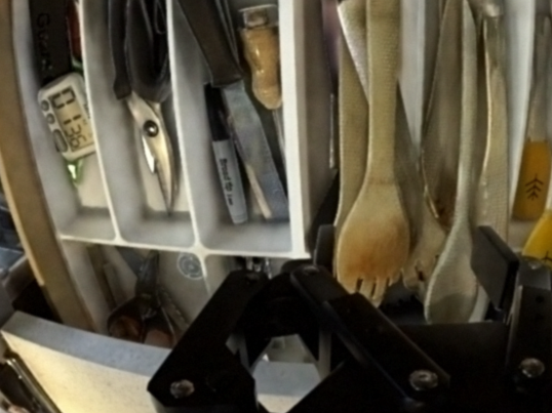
you're the gripper. is the knife @ [221, 59] less than 40cm from your fingertips?

yep

Along the gripper's pointing direction, how far is the fingertip plane from point [95, 14] in cm? Digits only.

13.3

Camera-to-wooden utensil @ [377, 239] range in cm? Digits only.

28.1

does the scissors @ [130, 49] fall within 50cm of gripper tips

yep

Left or right of the claw is point [95, 14]?

left

how much left or right till im lined up with point [156, 107]
[cm] Digits only. Use signs: + is left.

+19.5

